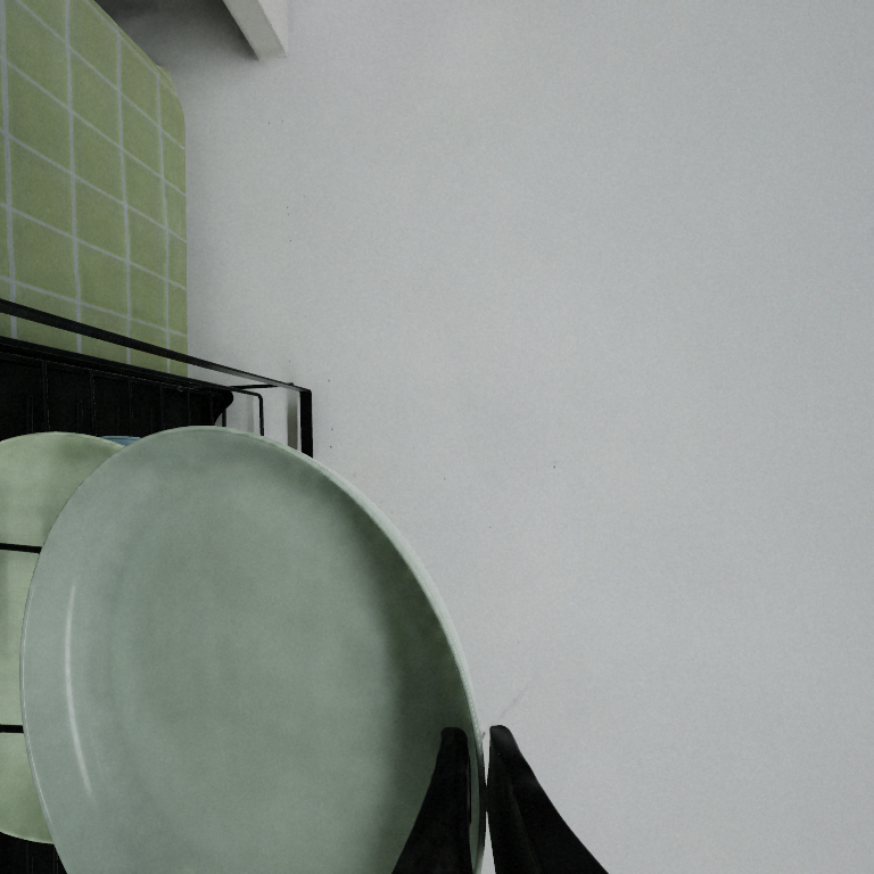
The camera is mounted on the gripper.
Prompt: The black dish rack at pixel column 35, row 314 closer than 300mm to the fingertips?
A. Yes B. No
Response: A.

